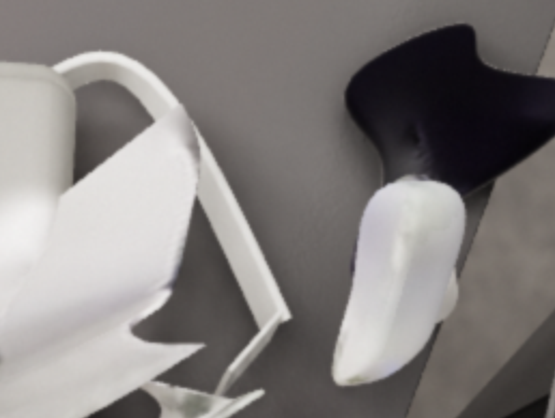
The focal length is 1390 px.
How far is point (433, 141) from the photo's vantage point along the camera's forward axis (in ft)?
2.17

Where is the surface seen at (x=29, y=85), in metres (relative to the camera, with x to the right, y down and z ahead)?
(-0.105, -0.052, 0.584)

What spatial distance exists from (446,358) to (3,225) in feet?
3.17

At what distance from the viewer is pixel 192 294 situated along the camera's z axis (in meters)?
0.65

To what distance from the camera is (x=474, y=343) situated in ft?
4.86

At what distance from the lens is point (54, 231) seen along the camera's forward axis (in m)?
0.56

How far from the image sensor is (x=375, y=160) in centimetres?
68.4

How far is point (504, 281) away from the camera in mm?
1509

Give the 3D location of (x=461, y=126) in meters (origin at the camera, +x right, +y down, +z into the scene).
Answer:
(0.087, -0.039, 0.665)

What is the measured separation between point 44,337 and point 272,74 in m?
0.21

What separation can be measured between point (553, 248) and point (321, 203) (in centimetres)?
90.5

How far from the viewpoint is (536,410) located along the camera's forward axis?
109.5 cm

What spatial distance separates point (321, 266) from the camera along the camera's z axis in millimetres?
661

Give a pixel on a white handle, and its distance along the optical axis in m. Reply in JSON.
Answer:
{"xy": [371, 345], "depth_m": 0.551}
